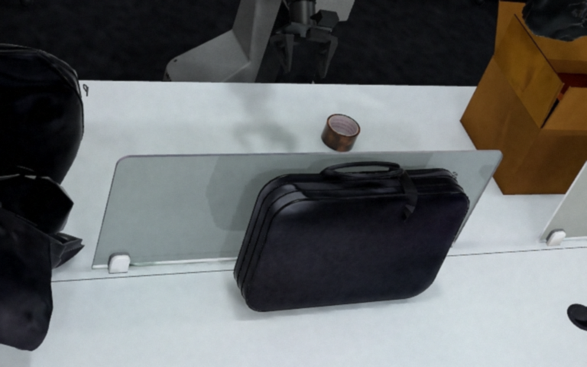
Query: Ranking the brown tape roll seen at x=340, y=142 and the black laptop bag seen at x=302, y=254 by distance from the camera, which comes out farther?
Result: brown tape roll
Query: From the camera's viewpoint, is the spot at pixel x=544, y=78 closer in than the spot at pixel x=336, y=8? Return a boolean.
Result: True
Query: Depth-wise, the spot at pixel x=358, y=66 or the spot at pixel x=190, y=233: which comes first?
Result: spot at pixel x=190, y=233
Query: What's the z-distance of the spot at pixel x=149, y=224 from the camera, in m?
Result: 2.04
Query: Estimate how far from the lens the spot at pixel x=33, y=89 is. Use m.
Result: 1.78
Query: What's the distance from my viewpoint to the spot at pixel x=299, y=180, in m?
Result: 1.98
